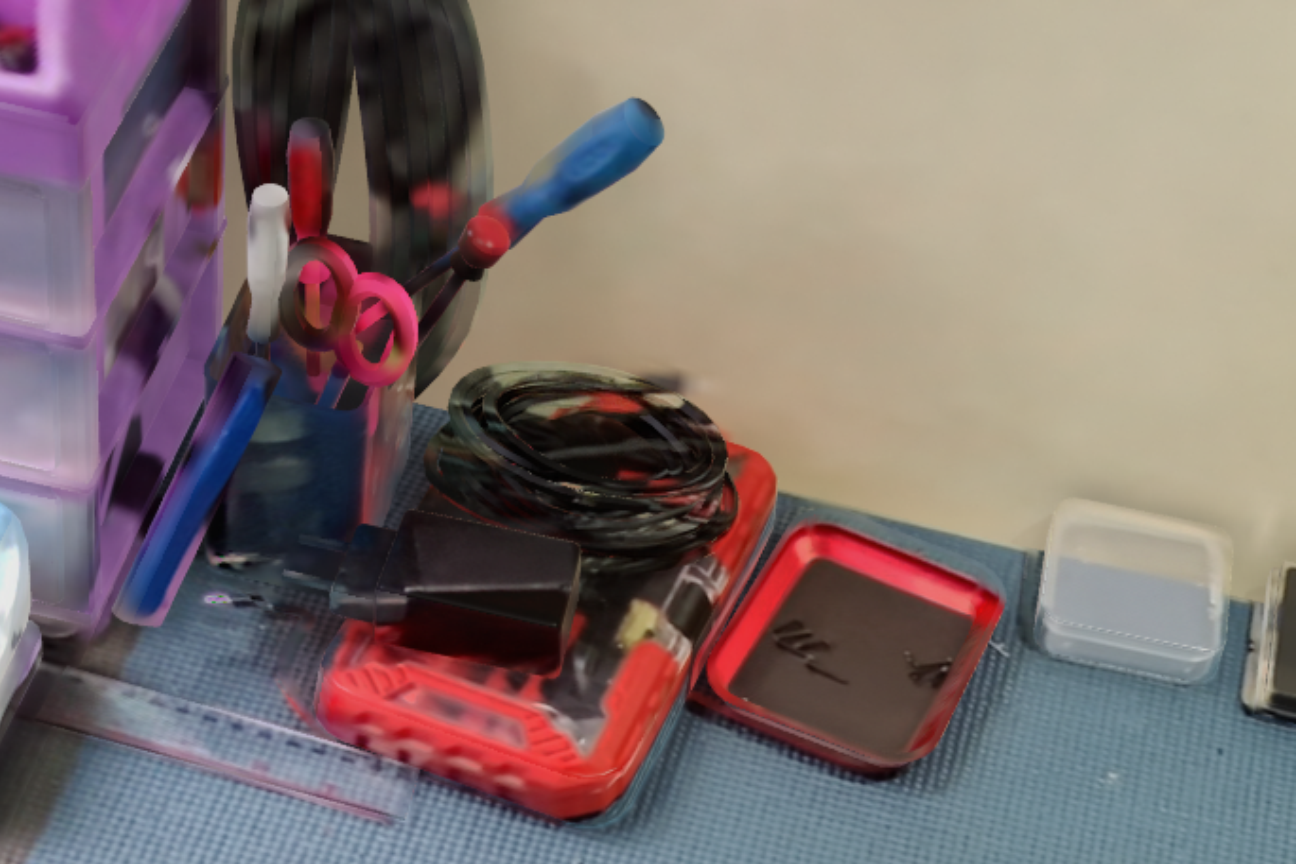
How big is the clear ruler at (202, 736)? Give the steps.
True size ≈ 12.9 cm
Opposite edges: (51, 693), (412, 796)
Size in the image = √((412 - 51)² + (796 - 693)²) = 375 px
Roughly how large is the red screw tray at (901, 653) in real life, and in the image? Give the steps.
True size ≈ 8.5 cm
Opposite edges: (745, 594), (970, 679)
Size in the image = √((970 - 745)² + (679 - 594)²) = 241 px
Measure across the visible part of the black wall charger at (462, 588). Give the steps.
True size ≈ 8.1 cm
Opposite edges: (340, 563), (574, 612)
Size in the image = √((574 - 340)² + (612 - 563)²) = 239 px
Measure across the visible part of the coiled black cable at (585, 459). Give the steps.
True size ≈ 11.1 cm
Opposite edges: (448, 399), (735, 526)
Size in the image = √((735 - 448)² + (526 - 399)²) = 314 px
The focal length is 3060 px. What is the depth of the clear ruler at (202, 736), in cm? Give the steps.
Depth = focal length · true size / size in the image = 3060 · 12.9 / 375 = 105.3 cm
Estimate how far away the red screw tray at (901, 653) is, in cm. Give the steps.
Depth = focal length · true size / size in the image = 3060 · 8.5 / 241 = 107.9 cm
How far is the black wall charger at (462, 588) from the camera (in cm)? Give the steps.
Depth = focal length · true size / size in the image = 3060 · 8.1 / 239 = 103.7 cm
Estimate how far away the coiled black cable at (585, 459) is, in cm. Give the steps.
Depth = focal length · true size / size in the image = 3060 · 11.1 / 314 = 108.2 cm
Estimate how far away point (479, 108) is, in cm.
103.5
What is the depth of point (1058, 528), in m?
1.122
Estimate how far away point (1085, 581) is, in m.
1.104
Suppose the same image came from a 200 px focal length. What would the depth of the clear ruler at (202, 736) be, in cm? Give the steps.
Depth = focal length · true size / size in the image = 200 · 12.9 / 375 = 6.9 cm
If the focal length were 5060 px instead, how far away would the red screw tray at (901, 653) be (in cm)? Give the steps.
Depth = focal length · true size / size in the image = 5060 · 8.5 / 241 = 178.5 cm
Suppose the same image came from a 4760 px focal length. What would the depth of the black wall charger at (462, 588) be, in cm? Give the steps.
Depth = focal length · true size / size in the image = 4760 · 8.1 / 239 = 161.3 cm
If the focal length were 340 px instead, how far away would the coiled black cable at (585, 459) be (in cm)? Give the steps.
Depth = focal length · true size / size in the image = 340 · 11.1 / 314 = 12.0 cm
